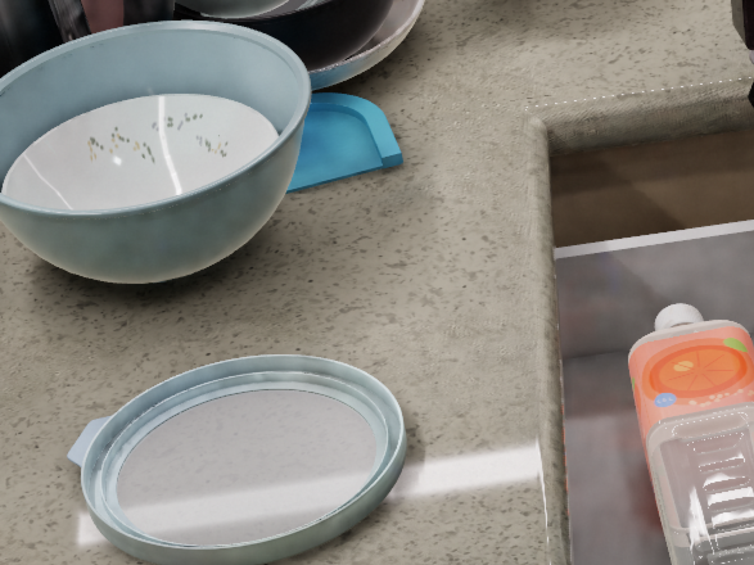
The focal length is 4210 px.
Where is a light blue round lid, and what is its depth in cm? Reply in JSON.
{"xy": [197, 495], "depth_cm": 241.5}
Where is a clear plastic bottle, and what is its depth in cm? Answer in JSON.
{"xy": [730, 438], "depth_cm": 246.9}
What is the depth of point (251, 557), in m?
2.351
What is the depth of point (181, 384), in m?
2.496
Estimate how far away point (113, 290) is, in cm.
260.6
